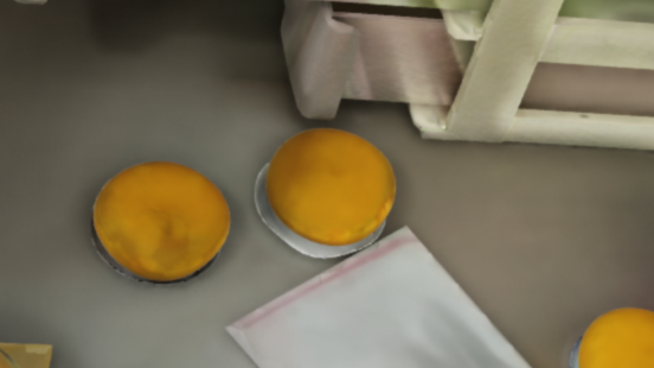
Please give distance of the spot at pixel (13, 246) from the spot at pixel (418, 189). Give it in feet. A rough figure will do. It comes to 1 ft.
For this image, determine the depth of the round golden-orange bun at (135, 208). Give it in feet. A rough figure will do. I'd say 5 ft.
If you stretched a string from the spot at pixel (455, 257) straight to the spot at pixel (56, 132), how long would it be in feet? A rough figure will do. Straight line: 1 ft.
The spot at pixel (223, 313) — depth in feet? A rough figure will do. It's 5 ft away.
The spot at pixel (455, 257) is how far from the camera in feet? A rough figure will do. It's about 5 ft away.
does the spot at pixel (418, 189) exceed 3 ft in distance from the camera yep
